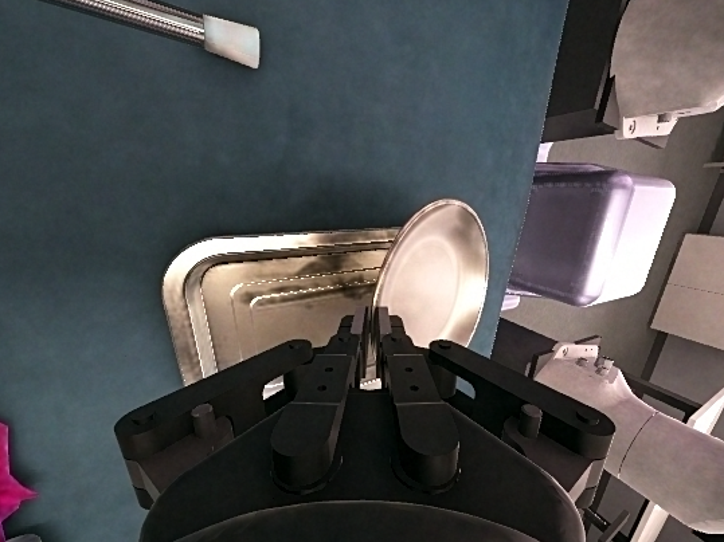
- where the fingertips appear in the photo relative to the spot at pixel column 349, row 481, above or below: above
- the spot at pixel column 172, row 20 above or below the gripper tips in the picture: above
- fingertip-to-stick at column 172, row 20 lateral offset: left 101 mm
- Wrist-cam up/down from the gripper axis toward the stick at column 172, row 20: up
